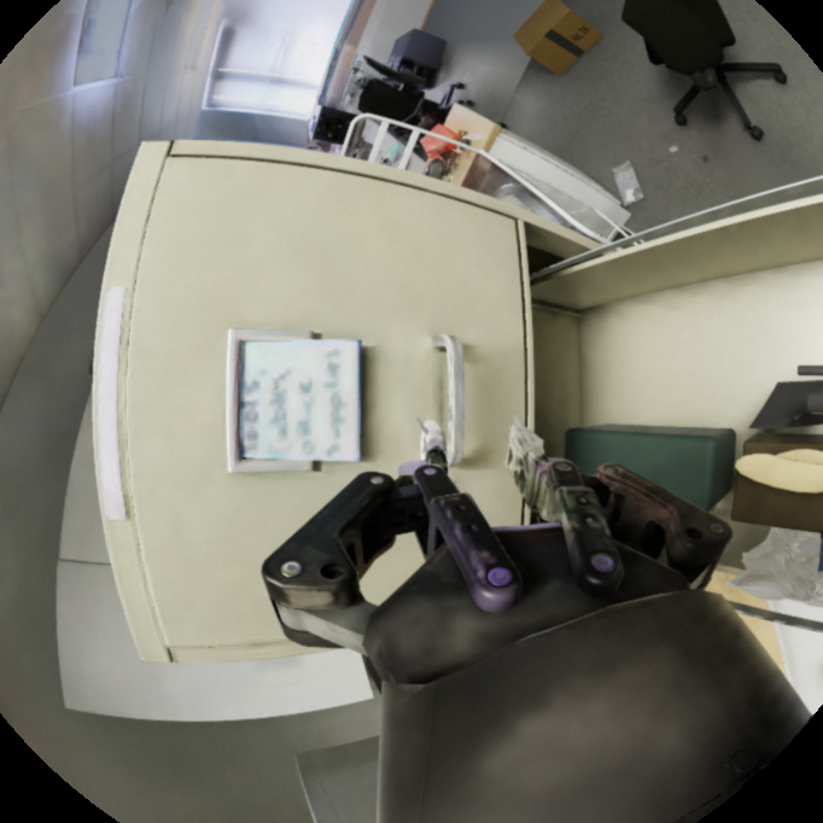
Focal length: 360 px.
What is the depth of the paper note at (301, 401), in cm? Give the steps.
Real size: about 7.4 cm
Opposite edges: (301, 340), (301, 459)
Size in the image = 459 - 340 = 119 px
Depth = focal length * real size / size in the image = 360 * 7.4 / 119 = 22.4 cm
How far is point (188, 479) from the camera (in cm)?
18.7
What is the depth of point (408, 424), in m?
0.252
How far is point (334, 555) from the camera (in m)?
0.080
